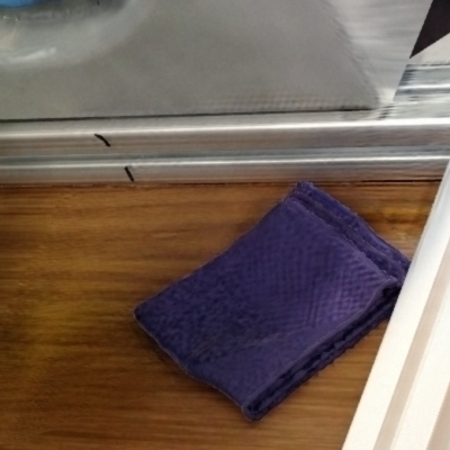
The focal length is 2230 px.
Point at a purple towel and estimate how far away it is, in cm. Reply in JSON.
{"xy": [249, 296], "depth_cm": 104.1}
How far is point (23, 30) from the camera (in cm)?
111.1
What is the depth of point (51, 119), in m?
1.13
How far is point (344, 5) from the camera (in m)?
1.00
